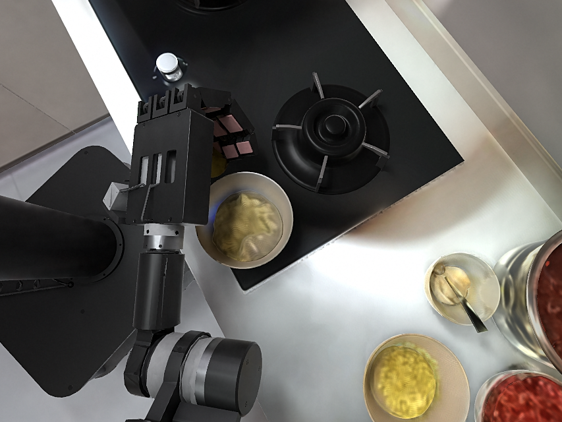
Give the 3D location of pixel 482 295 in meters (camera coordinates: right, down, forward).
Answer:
(0.310, 0.130, 0.448)

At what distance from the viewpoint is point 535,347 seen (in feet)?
1.274

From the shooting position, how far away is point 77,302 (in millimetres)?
863

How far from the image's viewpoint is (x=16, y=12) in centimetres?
84.3

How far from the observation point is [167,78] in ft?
1.797

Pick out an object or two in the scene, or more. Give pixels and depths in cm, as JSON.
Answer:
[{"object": "stove knob", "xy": [167, 60], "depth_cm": 53.2}, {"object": "pale yellow food", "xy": [259, 224], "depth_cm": 46.5}, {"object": "small metal spoon", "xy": [466, 305], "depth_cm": 43.0}, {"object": "chopped yellow food", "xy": [410, 383], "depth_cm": 42.3}]

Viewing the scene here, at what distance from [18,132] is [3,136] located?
5.0cm

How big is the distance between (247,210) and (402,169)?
0.280m

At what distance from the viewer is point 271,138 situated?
0.530 m

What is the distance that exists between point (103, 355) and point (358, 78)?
0.959 meters

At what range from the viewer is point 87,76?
1.126 metres

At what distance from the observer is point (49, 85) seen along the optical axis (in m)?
1.078

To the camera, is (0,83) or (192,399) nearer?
(192,399)

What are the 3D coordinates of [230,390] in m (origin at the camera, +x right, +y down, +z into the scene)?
(-0.047, 0.167, 0.277)

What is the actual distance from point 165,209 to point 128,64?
39.3cm

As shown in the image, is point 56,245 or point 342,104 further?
point 56,245

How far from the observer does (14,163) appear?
1.305 m
